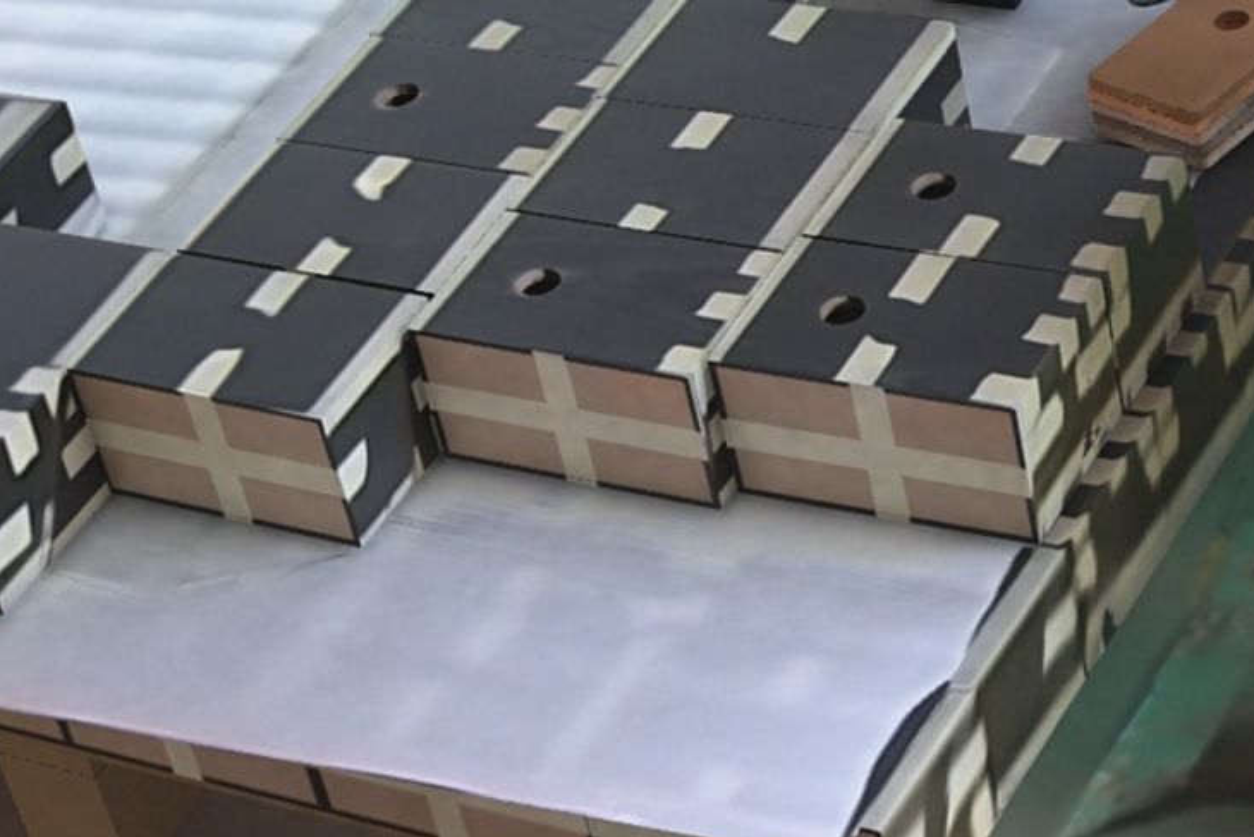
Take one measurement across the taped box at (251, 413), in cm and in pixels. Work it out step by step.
True span ≈ 17.3 cm
Edges: (232, 520), (278, 271)
Span in the image = sqrt((278 - 232)^2 + (520 - 271)^2) = 253 px
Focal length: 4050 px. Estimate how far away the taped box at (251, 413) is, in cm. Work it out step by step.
Distance from the camera = focal length * true span / span in the image = 4050 * 17.3 / 253 = 276.9 cm
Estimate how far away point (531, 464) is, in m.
2.709
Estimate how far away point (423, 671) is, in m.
2.586
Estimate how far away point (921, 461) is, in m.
2.544
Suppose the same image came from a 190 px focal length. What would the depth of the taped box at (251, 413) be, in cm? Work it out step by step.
Distance from the camera = focal length * true span / span in the image = 190 * 17.3 / 253 = 13.0 cm
